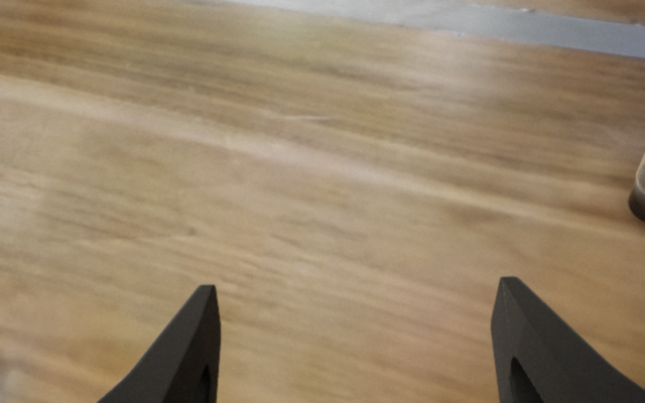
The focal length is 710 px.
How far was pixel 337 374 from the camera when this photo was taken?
0.247 metres

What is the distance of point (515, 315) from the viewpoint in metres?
0.121

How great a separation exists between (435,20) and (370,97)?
5.0cm

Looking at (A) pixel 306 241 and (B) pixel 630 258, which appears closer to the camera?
(B) pixel 630 258

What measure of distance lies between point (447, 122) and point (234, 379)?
13.3cm

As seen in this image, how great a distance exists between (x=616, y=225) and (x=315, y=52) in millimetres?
148

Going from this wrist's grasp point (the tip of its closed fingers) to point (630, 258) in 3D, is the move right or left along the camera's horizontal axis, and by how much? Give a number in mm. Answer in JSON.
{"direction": "right", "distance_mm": 103}

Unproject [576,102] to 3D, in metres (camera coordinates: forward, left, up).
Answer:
(0.287, -0.103, 0.040)

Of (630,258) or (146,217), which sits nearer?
(630,258)

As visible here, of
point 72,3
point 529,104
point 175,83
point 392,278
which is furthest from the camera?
point 72,3

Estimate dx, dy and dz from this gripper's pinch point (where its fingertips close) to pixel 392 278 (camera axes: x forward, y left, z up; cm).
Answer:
(12.5, -2.0, -0.9)

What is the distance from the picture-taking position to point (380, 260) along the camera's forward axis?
0.266 meters

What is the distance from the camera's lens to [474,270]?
0.258 meters

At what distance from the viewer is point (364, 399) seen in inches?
9.51

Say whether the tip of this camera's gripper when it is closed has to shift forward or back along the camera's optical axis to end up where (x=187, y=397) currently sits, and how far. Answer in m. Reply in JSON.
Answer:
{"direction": "back", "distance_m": 0.027}

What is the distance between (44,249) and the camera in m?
0.292

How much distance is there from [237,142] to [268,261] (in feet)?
0.195

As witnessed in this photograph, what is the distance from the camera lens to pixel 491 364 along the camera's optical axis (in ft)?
0.789

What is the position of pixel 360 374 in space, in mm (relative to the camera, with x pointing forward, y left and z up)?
(246, -13, -60)

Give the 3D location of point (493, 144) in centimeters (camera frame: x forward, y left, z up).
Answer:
(28.3, -6.8, 2.3)

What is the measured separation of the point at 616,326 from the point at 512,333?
137 millimetres

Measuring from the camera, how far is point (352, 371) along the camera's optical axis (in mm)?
247

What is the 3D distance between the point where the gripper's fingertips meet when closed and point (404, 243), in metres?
0.134

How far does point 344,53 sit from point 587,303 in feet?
0.492

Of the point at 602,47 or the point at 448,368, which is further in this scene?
the point at 602,47

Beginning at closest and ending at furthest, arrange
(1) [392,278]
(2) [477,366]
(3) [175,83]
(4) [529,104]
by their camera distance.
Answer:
(2) [477,366] < (1) [392,278] < (4) [529,104] < (3) [175,83]

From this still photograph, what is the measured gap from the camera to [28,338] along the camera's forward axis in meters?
0.273
